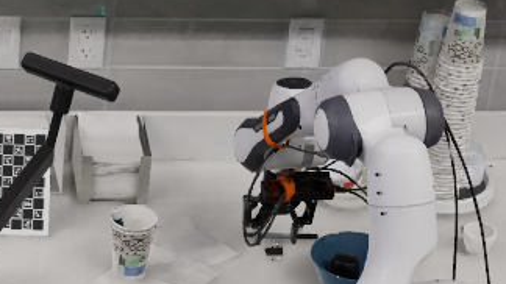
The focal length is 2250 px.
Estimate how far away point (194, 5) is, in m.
4.459
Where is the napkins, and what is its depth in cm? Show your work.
Pixel: (97, 131)
Opposite edges: (82, 137), (143, 137)
Size in the image = 143 - 82 = 61 px
True size ~ 12.2 cm
Depth = focal length * true size / size in the image = 2250 * 12.2 / 61 = 450.0 cm
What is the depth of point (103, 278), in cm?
423.4
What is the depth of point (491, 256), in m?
4.416
